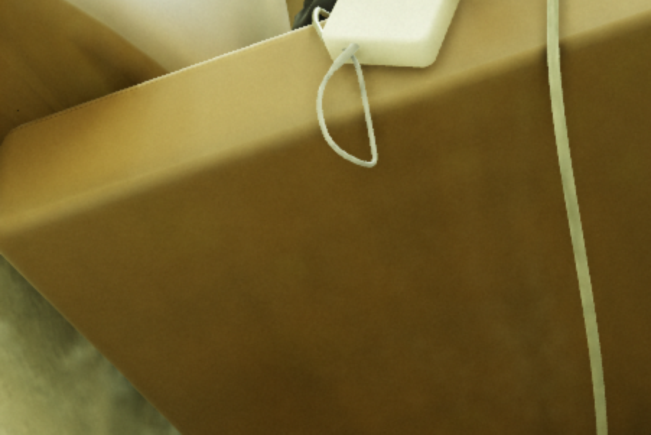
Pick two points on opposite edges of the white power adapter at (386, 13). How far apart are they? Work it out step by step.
Actual size ≈ 7.8 cm
Opposite edges: (332, 12), (452, 15)
Size in pixels = √((452 - 332)² + (15 - 12)²) = 120 px
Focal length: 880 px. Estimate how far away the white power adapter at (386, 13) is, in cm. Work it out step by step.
Distance = focal length · actual size / size in pixels = 880 · 7.8 / 120 = 57.2 cm
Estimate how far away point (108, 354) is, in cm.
68.3
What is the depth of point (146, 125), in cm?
59.2
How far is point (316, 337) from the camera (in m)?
0.708
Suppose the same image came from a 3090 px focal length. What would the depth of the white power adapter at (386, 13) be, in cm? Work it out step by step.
Distance = focal length · actual size / size in pixels = 3090 · 7.8 / 120 = 200.8 cm
